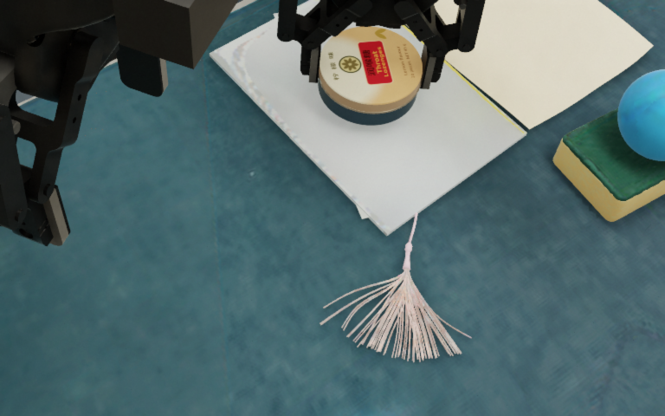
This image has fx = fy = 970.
Report the depth value at the point at (591, 8). Give it in millimeters. Tell me briefly.
In this image, the depth of the point at (591, 8) is roughly 806 mm.

Depth reading at the round tin at (387, 119), in millimeters? Tell me briefly.
The round tin at (387, 119) lies at roughly 711 mm from the camera.

How far back from the lens is the point at (577, 17), in millimeters? Tell me briefly.
The depth of the point at (577, 17) is 801 mm.

Could you check if the point at (607, 43) is closer to the camera than 1000 mm?
Yes

Quick one: depth of the point at (521, 90), in millimeters? Tell me briefly.
Relative to the camera, the point at (521, 90) sits at a depth of 757 mm.

